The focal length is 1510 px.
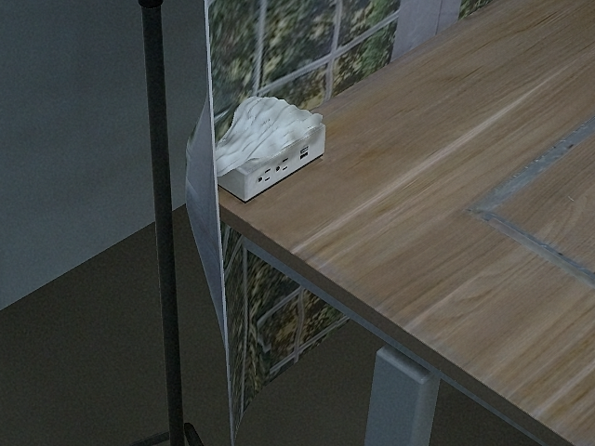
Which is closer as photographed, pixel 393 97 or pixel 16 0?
pixel 393 97

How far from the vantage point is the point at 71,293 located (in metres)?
2.90

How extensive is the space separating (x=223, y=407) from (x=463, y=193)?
100.9cm

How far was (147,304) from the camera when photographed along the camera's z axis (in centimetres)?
288.7

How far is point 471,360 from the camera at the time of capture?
1609 mm

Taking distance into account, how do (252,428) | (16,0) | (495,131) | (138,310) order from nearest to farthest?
(495,131)
(16,0)
(252,428)
(138,310)

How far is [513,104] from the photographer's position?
196.5cm

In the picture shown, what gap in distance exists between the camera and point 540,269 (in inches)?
67.92

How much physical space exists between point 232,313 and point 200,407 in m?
0.74

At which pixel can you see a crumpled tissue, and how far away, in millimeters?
[263,138], 1784 millimeters

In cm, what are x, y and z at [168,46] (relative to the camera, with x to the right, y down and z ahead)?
(-24.1, -33.0, 282.1)

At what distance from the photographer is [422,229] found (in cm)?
176.7

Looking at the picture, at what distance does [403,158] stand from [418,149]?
0.092 ft

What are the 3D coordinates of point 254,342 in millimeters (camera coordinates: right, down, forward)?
(-61, 170, 2141)

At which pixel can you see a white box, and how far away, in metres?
(265, 174), 1.781 metres

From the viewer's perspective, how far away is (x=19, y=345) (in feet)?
9.14

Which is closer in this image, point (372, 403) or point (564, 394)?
point (564, 394)

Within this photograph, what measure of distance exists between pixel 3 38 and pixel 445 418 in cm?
102.4

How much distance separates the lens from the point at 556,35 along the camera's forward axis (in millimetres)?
2094
